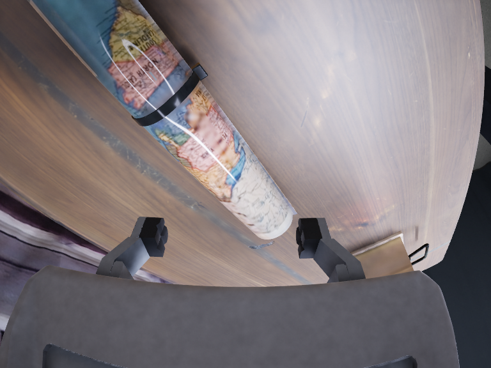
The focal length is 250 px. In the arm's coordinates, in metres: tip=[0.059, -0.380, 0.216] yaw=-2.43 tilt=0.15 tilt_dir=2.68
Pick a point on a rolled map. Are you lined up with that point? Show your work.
Rolled map: pixel (155, 91)
Going straight down, the gripper lands at: (228, 102)
Gap right in the picture: about -0.056 m
Gap up in the picture: about 0.041 m
Picture right, in the arm's axes = (cos(yaw), sin(yaw)) = (cos(-2.43), sin(-2.43)) = (-0.757, -0.653)
Picture up, in the arm's axes = (-sin(yaw), cos(yaw)) = (0.653, -0.757)
Move = gap right * picture right + gap up * picture up = -0.056 * (-0.757, -0.653) + 0.041 * (0.653, -0.757) = (0.069, 0.006) m
Goal = tip + move = (0.059, -0.380) + (0.069, 0.006) = (0.128, -0.374) m
Length of the move = sqrt(0.069^2 + 0.006^2) = 0.069 m
Lined up (within 0.02 m)? 0.069 >= 0.02, so no
